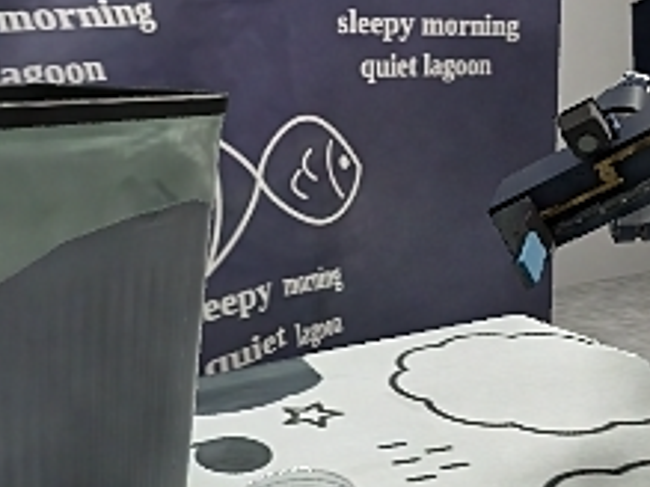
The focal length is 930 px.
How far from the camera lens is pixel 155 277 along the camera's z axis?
0.520 metres

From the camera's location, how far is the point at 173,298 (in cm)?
53.4

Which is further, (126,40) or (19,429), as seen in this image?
(126,40)

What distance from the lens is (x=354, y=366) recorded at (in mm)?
921

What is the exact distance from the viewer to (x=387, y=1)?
0.953 meters

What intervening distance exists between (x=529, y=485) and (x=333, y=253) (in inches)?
14.66

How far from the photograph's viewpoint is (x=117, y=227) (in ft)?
1.609

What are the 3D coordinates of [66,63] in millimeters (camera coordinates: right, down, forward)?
(-213, -150, 777)

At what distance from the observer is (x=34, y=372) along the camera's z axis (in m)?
0.470

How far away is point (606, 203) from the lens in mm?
561

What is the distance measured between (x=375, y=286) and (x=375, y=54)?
24.9cm

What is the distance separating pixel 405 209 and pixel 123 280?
0.550 metres

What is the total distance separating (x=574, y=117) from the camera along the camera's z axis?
1.794ft

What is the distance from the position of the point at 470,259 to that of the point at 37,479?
26.47 inches

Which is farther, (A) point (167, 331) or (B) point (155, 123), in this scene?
(A) point (167, 331)

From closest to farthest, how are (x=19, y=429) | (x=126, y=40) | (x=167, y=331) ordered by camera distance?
(x=19, y=429) → (x=167, y=331) → (x=126, y=40)

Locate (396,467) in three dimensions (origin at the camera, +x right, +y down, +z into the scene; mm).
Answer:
(54, 166, 698)
